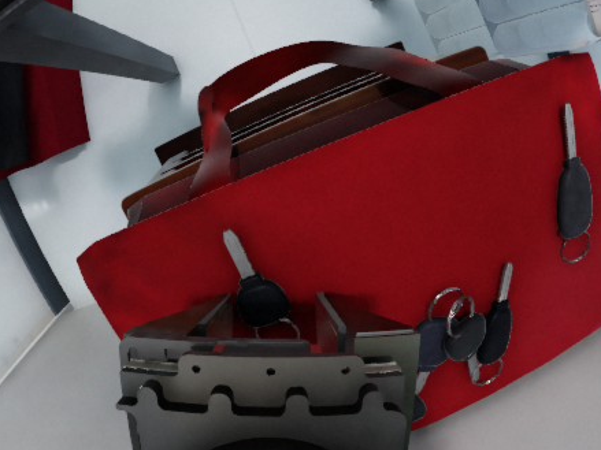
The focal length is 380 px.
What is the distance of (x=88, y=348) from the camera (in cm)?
54.7

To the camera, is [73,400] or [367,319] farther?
[73,400]

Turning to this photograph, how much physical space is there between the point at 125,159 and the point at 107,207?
0.392 ft

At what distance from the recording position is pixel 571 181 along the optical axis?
0.586ft

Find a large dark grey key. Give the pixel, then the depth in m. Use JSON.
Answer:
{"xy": [574, 214], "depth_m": 0.186}

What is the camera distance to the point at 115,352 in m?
0.507

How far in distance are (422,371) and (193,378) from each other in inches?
6.43

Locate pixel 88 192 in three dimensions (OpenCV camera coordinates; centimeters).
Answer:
(-47.2, -6.8, 74.2)

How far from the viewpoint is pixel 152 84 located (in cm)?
68.5

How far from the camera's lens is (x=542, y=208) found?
19.1cm

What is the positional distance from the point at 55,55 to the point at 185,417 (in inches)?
13.35

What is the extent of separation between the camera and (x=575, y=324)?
8.78 inches

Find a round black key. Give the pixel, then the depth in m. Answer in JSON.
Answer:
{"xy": [453, 343], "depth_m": 0.192}

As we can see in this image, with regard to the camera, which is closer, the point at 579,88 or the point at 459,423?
the point at 579,88

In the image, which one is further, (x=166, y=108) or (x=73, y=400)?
(x=166, y=108)

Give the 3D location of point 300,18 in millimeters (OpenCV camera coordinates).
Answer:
(4, -410, 668)

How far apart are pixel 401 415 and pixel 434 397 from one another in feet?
0.541

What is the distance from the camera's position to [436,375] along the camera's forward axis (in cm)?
22.2

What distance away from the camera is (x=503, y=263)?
0.654 ft
